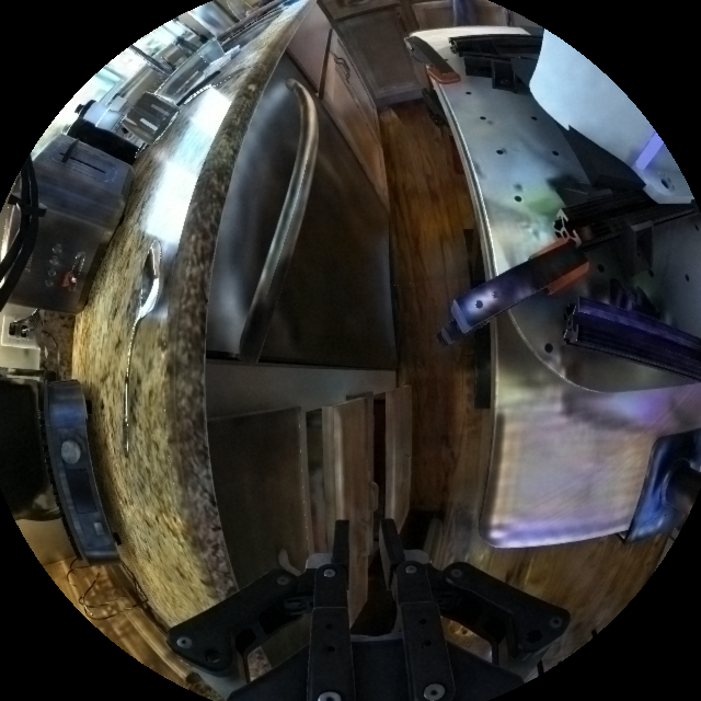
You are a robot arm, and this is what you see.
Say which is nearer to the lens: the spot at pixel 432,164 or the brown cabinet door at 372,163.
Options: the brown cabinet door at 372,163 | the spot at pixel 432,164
the brown cabinet door at 372,163
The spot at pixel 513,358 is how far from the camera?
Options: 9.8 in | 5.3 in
5.3 in
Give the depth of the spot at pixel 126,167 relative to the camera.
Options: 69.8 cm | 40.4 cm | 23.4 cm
23.4 cm
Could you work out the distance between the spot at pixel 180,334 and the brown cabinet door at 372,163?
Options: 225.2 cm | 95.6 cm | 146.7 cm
95.6 cm
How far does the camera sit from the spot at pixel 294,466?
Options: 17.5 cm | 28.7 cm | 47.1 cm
28.7 cm
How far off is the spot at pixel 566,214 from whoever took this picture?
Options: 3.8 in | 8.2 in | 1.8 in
3.8 in
